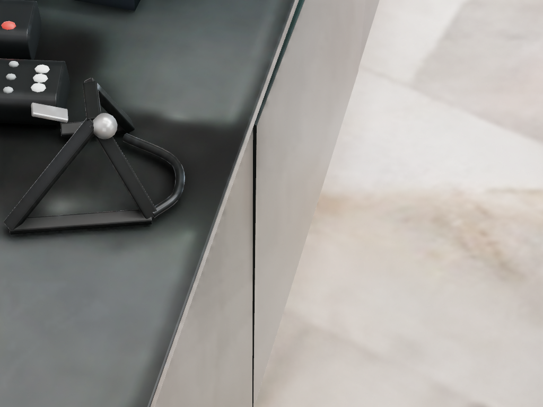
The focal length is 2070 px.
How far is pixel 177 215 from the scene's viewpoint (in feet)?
4.25

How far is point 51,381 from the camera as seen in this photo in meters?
1.21

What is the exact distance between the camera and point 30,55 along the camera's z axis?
1.38 metres

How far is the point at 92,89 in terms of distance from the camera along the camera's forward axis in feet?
4.17

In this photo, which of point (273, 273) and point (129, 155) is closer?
point (129, 155)

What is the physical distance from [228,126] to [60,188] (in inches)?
4.68

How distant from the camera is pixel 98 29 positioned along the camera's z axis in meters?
1.41

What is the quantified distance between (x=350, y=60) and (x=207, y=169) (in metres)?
0.48

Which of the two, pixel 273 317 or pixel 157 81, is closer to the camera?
pixel 157 81

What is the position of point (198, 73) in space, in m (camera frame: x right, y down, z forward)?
(-0.049, -0.087, 1.380)

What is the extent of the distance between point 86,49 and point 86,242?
0.17 metres

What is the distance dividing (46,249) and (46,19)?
0.676ft

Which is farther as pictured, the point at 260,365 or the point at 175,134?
the point at 260,365

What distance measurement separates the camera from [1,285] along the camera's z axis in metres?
1.26

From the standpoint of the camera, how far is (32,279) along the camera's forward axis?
1263mm

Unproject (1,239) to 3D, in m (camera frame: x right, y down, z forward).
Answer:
(-0.168, 0.023, 1.284)

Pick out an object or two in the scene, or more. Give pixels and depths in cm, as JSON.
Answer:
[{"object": "black stand", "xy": [96, 120], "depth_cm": 125.1}]

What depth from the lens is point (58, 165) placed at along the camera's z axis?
4.146 ft
